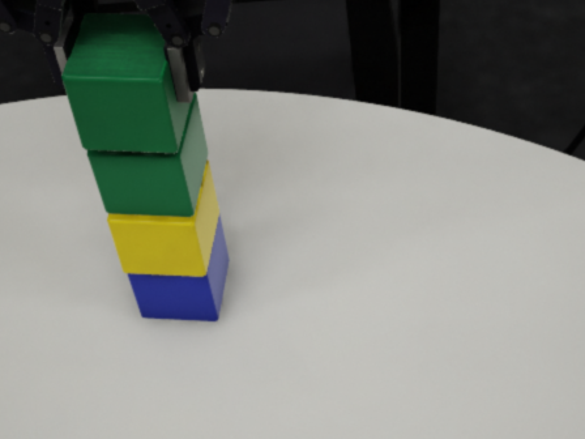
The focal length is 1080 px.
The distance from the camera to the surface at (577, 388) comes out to 617 millimetres.
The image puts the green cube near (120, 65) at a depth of 513 millimetres.
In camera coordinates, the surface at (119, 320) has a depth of 673 millimetres.
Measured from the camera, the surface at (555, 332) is 642 millimetres away.
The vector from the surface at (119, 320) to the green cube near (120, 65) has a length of 211 millimetres.
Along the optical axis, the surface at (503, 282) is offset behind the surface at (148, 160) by 114 millimetres.
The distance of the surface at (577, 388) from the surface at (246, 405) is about 191 millimetres.
